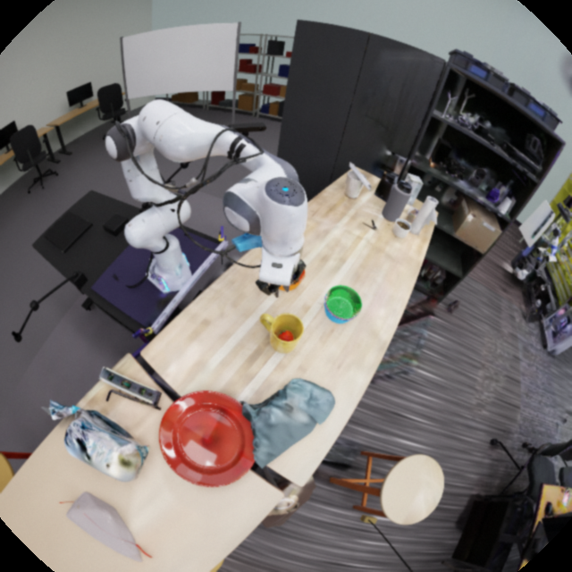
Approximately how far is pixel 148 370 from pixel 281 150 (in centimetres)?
182.1

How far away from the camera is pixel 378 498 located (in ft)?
3.797

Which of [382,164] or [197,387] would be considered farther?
[382,164]

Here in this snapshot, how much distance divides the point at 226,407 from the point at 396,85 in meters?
1.718

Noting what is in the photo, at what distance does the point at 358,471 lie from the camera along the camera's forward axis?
1270 mm

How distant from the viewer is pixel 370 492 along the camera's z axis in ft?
2.673

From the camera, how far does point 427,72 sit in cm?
88.8

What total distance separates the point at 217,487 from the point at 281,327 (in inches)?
19.29

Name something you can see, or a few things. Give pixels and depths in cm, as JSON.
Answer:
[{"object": "blue grey cloth", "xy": [286, 425], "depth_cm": 57.9}, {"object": "pale grey bag", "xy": [98, 503], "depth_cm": 34.0}, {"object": "white paper towel roll", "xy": [423, 217], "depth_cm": 103.1}, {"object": "stool", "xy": [413, 485], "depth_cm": 74.3}, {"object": "blue white bread bag", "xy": [96, 432], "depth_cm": 42.1}, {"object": "red plate", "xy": [190, 449], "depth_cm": 52.3}]

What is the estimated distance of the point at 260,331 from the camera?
2.468 ft

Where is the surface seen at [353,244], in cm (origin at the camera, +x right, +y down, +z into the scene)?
(28.0, -17.2, 101.7)

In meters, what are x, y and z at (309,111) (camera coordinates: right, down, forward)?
(0.155, -1.141, 1.381)

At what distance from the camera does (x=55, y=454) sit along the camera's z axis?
1.325 ft

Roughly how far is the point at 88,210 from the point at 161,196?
1.078 metres

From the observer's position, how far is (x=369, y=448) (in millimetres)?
1367

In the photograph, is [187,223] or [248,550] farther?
[187,223]

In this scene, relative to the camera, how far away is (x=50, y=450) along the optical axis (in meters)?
0.403

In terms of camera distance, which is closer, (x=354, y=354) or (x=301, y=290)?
(x=354, y=354)
